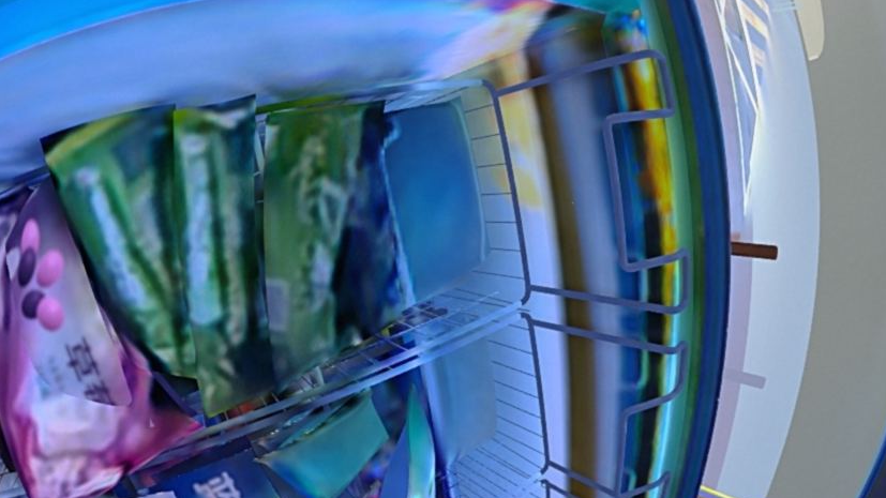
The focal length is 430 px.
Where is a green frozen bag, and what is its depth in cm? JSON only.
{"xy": [324, 261], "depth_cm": 25.4}
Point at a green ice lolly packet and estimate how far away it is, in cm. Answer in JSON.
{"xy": [211, 297], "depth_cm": 22.5}
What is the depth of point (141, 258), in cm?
19.6
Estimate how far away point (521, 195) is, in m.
0.327
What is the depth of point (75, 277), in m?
0.183
